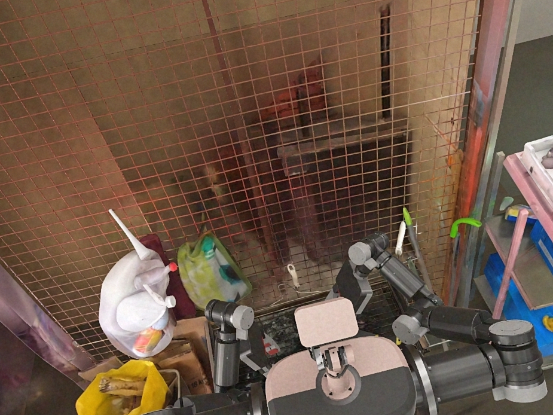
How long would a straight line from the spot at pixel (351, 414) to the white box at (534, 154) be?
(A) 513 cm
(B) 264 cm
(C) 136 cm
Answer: C
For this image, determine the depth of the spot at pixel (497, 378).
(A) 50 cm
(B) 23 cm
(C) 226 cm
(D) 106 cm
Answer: D
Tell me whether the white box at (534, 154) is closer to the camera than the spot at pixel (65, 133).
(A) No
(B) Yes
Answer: B
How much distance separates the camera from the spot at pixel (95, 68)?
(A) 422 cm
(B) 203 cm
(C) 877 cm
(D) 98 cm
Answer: B
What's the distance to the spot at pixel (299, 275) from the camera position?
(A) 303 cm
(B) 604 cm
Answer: A
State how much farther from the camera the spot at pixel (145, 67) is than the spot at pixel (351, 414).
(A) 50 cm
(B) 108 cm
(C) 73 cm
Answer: B
